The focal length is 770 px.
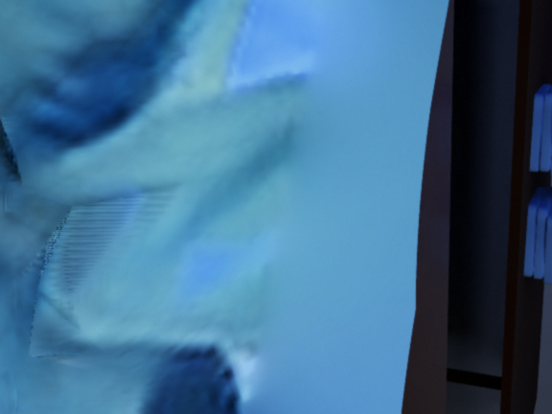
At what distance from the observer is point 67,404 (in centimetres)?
22.6

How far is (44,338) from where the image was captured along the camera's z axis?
16.8cm

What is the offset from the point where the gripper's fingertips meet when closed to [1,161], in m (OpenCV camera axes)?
(0.000, 0.026, 0.075)

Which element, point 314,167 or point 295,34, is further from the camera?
point 314,167

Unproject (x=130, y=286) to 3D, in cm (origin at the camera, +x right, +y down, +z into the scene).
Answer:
(-3.7, 2.0, 19.6)

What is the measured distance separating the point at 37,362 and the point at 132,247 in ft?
0.15

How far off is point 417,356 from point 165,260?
41.01 inches

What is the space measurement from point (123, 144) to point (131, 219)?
30mm

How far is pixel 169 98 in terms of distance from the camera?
9.81 inches

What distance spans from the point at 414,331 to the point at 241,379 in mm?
938

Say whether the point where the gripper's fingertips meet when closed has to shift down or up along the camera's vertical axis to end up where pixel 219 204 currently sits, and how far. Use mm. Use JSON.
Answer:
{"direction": "down", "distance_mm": 41}

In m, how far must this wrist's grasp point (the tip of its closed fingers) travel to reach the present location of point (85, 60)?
0.10

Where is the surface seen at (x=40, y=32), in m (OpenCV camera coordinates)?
(-0.084, -0.062, 0.274)

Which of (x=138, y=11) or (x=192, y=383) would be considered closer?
(x=192, y=383)

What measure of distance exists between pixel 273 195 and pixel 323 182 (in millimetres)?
32

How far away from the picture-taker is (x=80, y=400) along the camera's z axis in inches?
8.81

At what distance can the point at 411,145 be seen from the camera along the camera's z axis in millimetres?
367

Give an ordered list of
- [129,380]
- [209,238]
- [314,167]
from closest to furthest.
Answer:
[129,380] < [209,238] < [314,167]

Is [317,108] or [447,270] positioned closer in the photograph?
[317,108]

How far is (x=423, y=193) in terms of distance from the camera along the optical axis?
1.15m

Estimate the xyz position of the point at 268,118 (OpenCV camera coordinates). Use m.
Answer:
(-0.003, -0.033, 0.290)

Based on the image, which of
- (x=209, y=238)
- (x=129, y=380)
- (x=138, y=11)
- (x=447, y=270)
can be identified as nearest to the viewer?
(x=129, y=380)

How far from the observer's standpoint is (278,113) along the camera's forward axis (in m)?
0.29

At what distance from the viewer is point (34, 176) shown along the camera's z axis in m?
0.24

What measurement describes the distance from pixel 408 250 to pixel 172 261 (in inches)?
6.64

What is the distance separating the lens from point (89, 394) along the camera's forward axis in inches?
8.71
